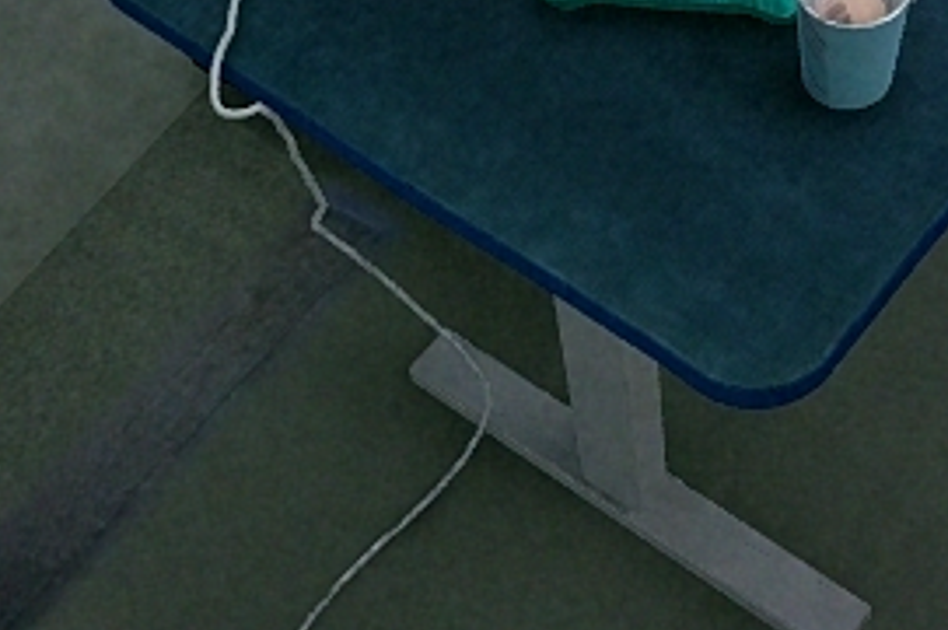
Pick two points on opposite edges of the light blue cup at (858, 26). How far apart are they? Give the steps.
True size ≈ 7.2 cm
Endpoints: (798, 6), (898, 40)
Size in the image = √((898 - 798)² + (40 - 6)²) = 106 px
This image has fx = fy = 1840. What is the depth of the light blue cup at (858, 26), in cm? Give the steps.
Distance = focal length · true size / size in the image = 1840 · 7.2 / 106 = 125.0 cm
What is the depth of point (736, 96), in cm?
131.5
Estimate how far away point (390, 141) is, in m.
1.33
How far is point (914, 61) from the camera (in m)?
1.31
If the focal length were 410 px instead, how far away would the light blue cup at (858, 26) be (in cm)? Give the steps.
Distance = focal length · true size / size in the image = 410 · 7.2 / 106 = 27.8 cm
